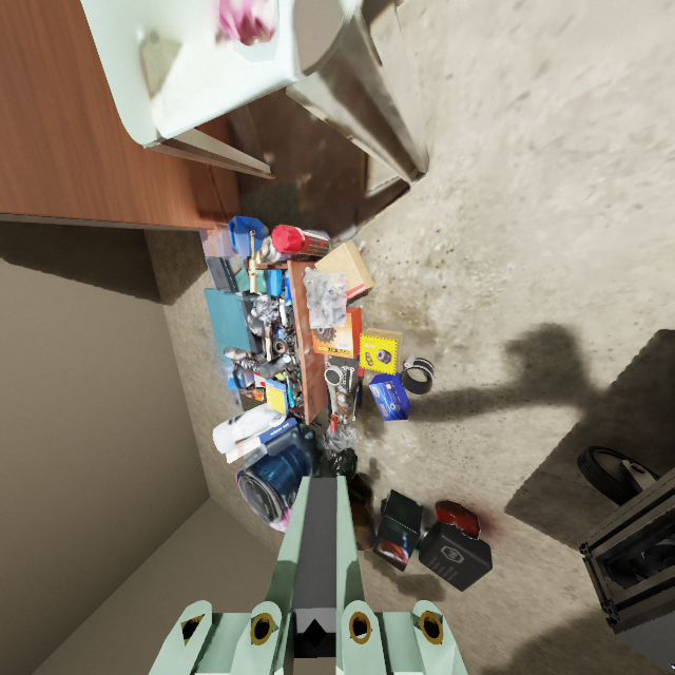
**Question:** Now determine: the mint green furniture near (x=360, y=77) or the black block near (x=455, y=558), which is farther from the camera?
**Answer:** the black block

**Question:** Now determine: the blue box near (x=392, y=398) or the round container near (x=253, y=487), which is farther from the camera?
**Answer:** the round container

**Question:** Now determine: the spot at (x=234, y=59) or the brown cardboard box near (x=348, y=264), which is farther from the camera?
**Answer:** the brown cardboard box near (x=348, y=264)

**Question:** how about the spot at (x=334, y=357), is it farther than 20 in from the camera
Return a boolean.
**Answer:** true

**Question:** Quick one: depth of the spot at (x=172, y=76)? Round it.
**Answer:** 30 cm

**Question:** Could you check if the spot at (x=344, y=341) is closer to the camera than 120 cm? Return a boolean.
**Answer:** true

